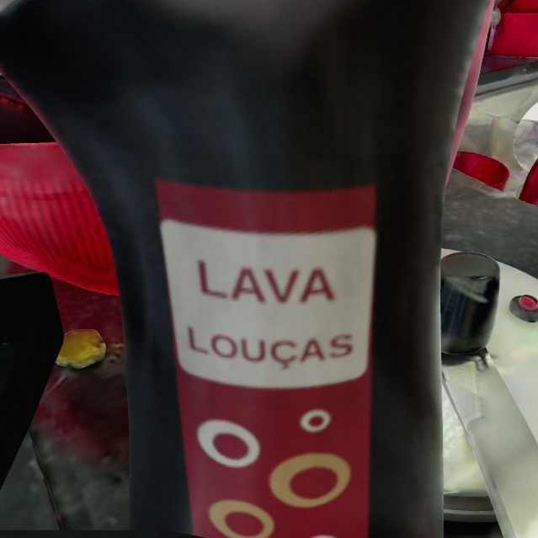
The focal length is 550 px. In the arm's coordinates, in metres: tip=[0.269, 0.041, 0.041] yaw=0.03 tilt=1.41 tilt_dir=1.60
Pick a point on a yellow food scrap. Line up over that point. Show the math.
Yellow food scrap: pixel (90, 346)
Going straight down, the gripper lands: below the image
Offset right in the image ≈ -0.108 m
Offset up in the image ≈ 0.117 m
Image right, in the arm's axes = (cos(yaw), sin(yaw)) = (cos(0.03), sin(0.03)) = (1.000, 0.030)
Image up, in the arm's axes = (-sin(yaw), cos(yaw)) = (-0.030, 1.000)
Move = offset right * image right + offset up * image up = -0.108 * (1.000, 0.030) + 0.117 * (-0.030, 1.000) = (-0.112, 0.114) m
Target = tip + move = (0.269, 0.041) + (-0.112, 0.114) = (0.157, 0.155) m
Distance to move = sqrt((-0.112)^2 + 0.114^2) = 0.160 m
Lined up already (within 0.02 m)? 0.160 >= 0.02, so no
